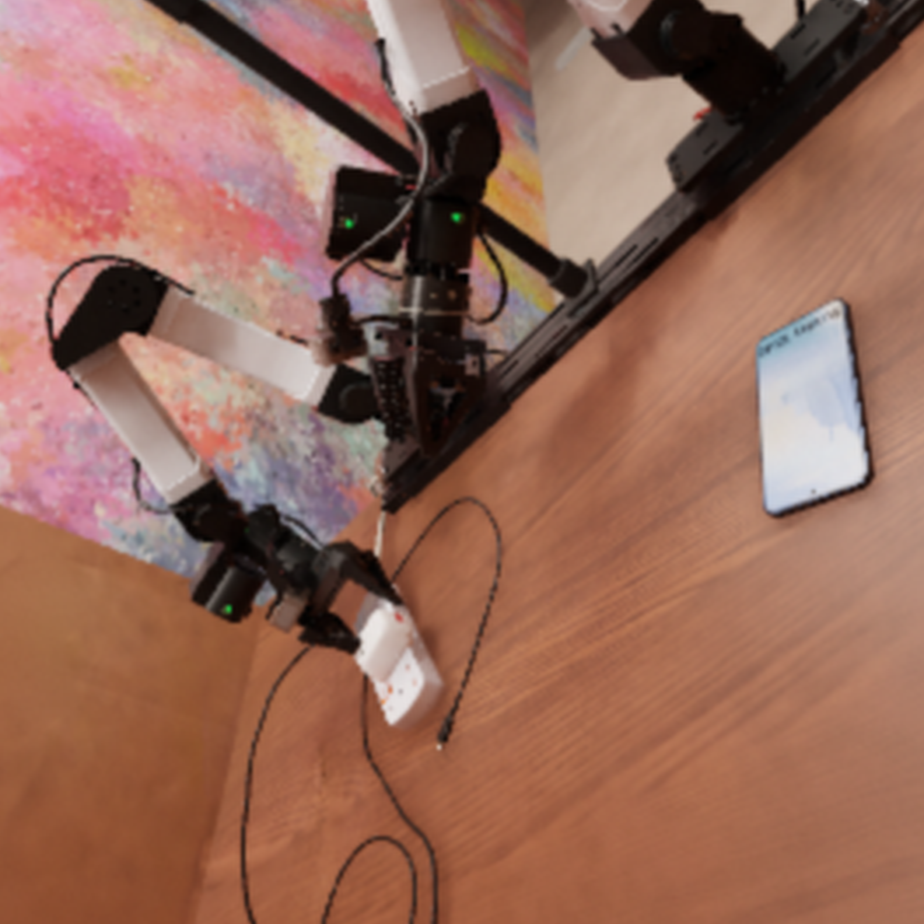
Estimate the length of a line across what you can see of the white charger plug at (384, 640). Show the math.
Real span ~ 6.6 cm
Edge pixels: (366, 671), (401, 613)
Span in pixels = sqrt((401 - 366)**2 + (671 - 613)**2) = 68 px
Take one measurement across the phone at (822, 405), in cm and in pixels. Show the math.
Real span ~ 7.5 cm
Edge pixels: (760, 414), (864, 400)
Span in pixels = sqrt((864 - 760)**2 + (414 - 400)**2) = 105 px
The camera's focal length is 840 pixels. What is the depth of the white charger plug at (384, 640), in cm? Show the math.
Distance from the camera = focal length * real span / span in pixels = 840 * 6.6 / 68 = 81.5 cm
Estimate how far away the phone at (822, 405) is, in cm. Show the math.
Distance from the camera = focal length * real span / span in pixels = 840 * 7.5 / 105 = 60.0 cm
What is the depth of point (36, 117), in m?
1.76
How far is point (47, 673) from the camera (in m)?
1.10
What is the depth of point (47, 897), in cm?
95.9
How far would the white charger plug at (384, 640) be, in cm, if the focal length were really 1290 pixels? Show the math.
Distance from the camera = focal length * real span / span in pixels = 1290 * 6.6 / 68 = 125.2 cm
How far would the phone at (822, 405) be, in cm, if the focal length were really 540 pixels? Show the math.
Distance from the camera = focal length * real span / span in pixels = 540 * 7.5 / 105 = 38.6 cm
